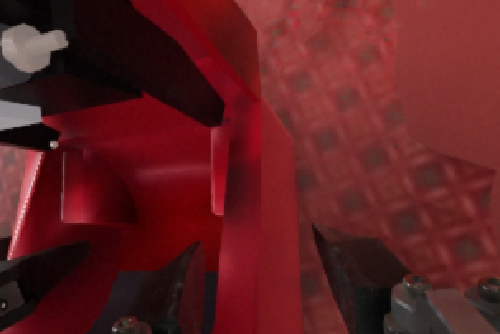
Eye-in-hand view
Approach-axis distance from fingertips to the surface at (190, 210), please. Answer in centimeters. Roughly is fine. 5 centimeters
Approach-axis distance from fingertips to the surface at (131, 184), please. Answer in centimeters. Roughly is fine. 6 centimeters
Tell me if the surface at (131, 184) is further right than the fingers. No
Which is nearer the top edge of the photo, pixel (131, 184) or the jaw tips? Pixel (131, 184)
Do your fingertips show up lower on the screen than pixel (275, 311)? No
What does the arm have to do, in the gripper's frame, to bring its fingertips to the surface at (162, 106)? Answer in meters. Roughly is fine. Left: 0.04 meters, up: 0.05 meters, forward: 0.02 meters
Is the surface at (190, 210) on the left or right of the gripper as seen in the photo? Left
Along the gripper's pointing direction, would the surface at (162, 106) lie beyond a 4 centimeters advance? No
